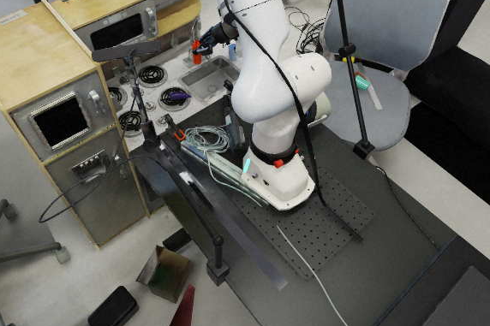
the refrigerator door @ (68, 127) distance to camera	1.2 metres
